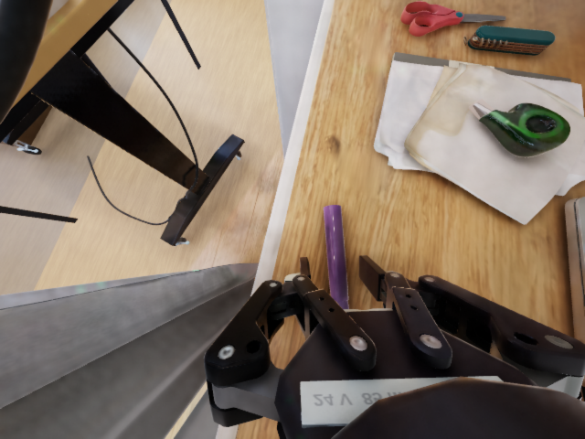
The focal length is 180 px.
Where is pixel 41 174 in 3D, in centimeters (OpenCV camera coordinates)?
(-148.4, -26.8, 104.3)

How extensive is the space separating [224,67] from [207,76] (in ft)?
0.42

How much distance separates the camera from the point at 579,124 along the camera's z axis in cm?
19.8

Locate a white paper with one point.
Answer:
[405, 90]

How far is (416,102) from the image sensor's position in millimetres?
211

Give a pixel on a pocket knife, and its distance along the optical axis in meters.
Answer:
(480, 41), 0.223 meters

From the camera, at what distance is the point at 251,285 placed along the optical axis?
79.7 centimetres

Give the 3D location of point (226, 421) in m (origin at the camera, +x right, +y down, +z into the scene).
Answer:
(-0.024, 0.073, 0.064)

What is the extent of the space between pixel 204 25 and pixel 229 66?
1.371ft

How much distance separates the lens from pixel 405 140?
19.7cm

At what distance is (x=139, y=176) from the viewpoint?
3.343ft

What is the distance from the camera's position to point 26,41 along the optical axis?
34 mm

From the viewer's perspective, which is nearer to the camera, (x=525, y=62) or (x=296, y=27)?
(x=525, y=62)

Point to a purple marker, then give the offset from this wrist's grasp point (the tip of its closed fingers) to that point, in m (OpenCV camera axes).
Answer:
(335, 237), offset (0.004, -0.026, 0.007)

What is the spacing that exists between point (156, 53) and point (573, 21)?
72.00 inches

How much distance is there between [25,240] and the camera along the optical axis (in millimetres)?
965

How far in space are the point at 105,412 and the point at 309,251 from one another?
263mm

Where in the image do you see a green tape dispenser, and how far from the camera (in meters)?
(528, 125), 0.182 meters

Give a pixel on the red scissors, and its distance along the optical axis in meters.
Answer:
(433, 17), 0.233 meters

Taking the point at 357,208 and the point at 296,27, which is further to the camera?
the point at 296,27

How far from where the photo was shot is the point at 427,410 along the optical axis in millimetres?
30

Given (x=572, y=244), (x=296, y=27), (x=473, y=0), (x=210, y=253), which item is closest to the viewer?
(x=572, y=244)

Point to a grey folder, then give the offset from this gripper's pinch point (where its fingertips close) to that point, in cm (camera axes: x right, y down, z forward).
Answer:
(404, 58), offset (10.6, -24.8, 6.1)
